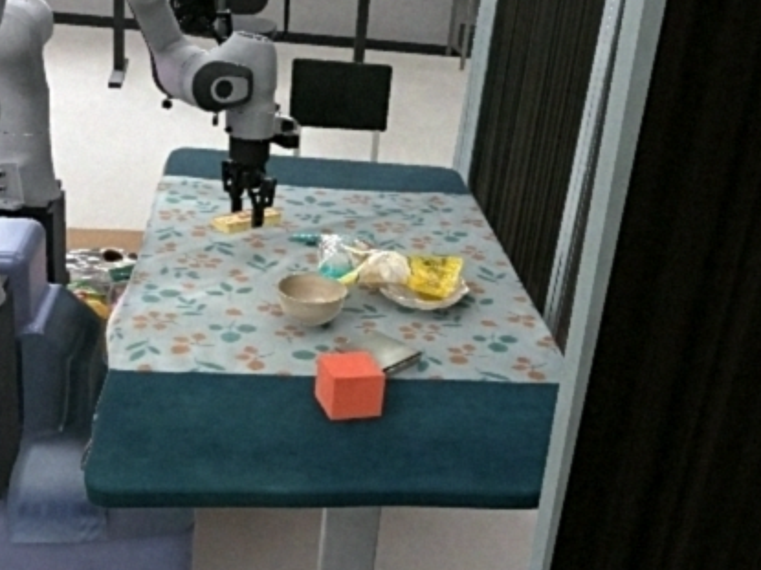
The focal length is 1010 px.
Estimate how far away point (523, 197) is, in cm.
248.2
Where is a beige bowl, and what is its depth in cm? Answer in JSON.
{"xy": [308, 288], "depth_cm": 173.4}
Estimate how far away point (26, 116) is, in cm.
193.3
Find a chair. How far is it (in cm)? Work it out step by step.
Location: (365, 88)
Edges: (289, 105), (388, 112)
Size in the image = √((388 − 289)² + (112 − 105)²) = 99 px
Physical size ≈ 30.5 cm
Distance = focal length × physical size / size in the image = 1010 × 30.5 / 99 = 311.2 cm
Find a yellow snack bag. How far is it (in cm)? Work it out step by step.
Location: (441, 275)
Edges: (354, 270), (457, 281)
Size in the image = √((457 − 354)² + (281 − 270)²) = 104 px
Physical size ≈ 18.7 cm
Distance = focal length × physical size / size in the image = 1010 × 18.7 / 104 = 181.6 cm
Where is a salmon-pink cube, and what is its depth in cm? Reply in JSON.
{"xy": [340, 387], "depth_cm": 139.7}
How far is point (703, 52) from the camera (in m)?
1.08
